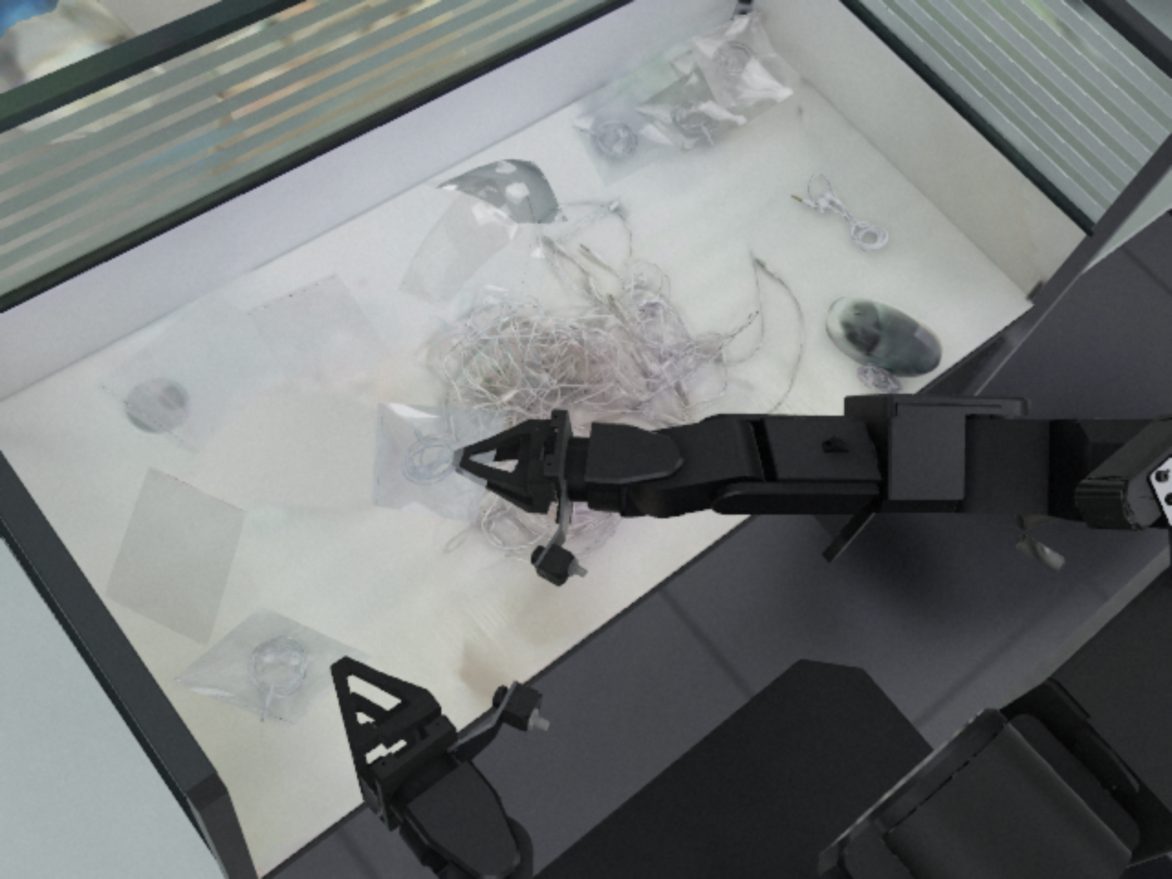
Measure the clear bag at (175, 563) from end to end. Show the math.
Actual span ≈ 12.9 cm
Edges: (155, 622), (201, 491)
Apparent span = √((201 − 155)² + (622 − 491)²) = 139 px
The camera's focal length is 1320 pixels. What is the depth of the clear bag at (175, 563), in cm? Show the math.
Distance = focal length × actual span ÷ apparent span = 1320 × 12.9 ÷ 139 = 122.5 cm
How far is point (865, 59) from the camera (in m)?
1.49
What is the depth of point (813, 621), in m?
2.08
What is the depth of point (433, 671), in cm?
117.7
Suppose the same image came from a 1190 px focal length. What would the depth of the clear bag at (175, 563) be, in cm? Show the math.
Distance = focal length × actual span ÷ apparent span = 1190 × 12.9 ÷ 139 = 110.4 cm
